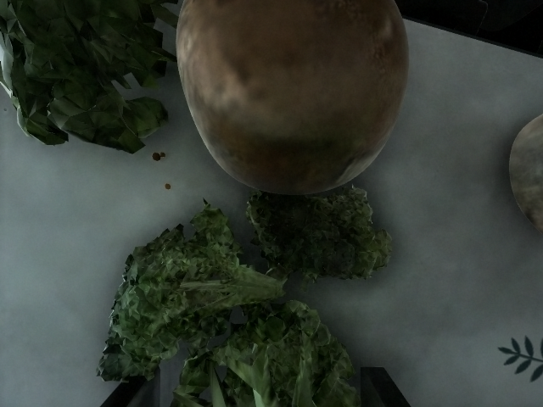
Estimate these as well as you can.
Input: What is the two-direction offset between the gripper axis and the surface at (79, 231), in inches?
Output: 2.6 inches to the left and 1.9 inches up
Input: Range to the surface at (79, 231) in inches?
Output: 3.7 inches
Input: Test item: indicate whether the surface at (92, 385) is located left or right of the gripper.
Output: Left
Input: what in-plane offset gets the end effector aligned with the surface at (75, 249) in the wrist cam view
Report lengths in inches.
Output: 2.7 inches to the left and 1.7 inches up
